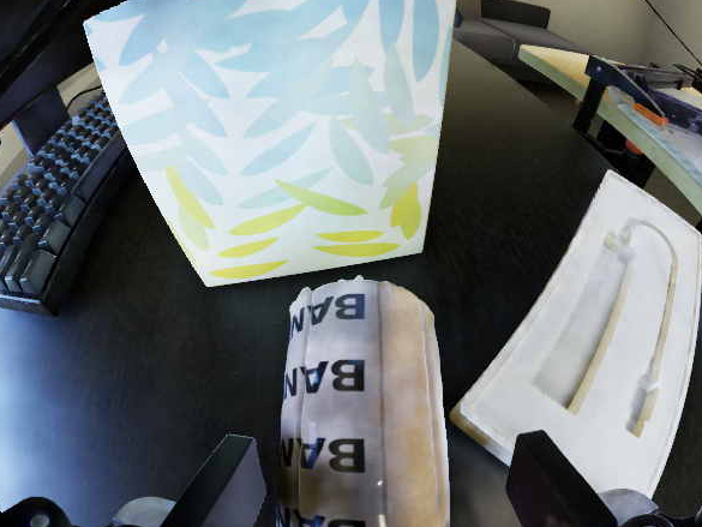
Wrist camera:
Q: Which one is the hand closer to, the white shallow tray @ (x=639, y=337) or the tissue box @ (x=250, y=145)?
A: The tissue box.
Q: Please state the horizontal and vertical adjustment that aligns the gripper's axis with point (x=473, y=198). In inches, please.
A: Right 2.2 inches / up 3.3 inches.
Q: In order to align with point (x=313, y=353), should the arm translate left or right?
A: Left.
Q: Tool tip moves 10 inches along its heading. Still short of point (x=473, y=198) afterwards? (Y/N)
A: N.
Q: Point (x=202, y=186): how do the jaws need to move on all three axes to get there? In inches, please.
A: Left 2.6 inches / up 3.1 inches / forward 1.3 inches.
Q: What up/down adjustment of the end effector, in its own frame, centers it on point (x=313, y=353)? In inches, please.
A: Up 1.2 inches.
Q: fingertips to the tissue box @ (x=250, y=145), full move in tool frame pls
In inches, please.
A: Left 1.7 inches / up 3.5 inches / forward 1.1 inches.
